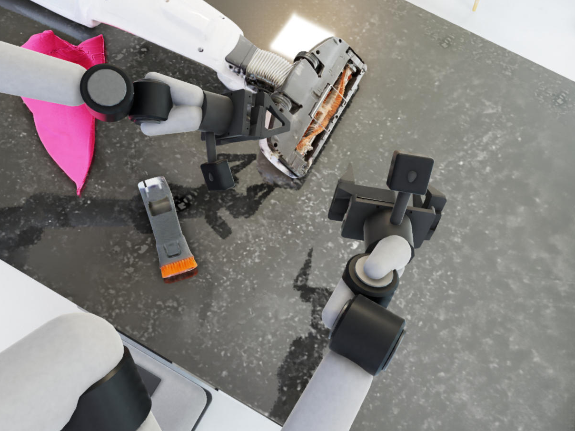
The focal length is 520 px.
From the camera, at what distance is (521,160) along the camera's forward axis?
93.4 centimetres

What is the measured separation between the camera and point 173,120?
695mm

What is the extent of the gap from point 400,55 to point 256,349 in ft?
2.04

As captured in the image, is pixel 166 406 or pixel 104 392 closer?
pixel 104 392

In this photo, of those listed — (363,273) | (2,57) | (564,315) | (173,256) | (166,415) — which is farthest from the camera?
(166,415)

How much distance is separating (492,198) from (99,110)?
0.65 metres

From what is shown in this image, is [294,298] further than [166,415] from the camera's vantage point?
No

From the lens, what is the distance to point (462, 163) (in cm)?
91.7

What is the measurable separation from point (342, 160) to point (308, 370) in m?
0.36

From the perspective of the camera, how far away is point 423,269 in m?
0.83

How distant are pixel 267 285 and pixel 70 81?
0.39 m

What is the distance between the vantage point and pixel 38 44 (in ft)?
2.92

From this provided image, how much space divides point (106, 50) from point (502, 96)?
740 mm

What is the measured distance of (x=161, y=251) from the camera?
2.497 ft

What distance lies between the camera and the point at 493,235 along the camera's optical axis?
34.06 inches

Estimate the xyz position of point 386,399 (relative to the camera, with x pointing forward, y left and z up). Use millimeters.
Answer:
(738, -141, -262)

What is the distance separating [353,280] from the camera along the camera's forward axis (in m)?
0.53

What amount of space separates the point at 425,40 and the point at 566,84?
11.33 inches

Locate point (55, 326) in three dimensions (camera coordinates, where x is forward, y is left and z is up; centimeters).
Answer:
(43.9, 19.8, -9.4)

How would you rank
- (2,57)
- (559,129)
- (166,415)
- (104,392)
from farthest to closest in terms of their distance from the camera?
(166,415) → (559,129) → (2,57) → (104,392)

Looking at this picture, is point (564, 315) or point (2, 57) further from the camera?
point (564, 315)

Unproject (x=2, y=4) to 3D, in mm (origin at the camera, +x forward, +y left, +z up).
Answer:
(941, 520, 385)

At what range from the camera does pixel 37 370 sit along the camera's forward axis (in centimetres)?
40.7
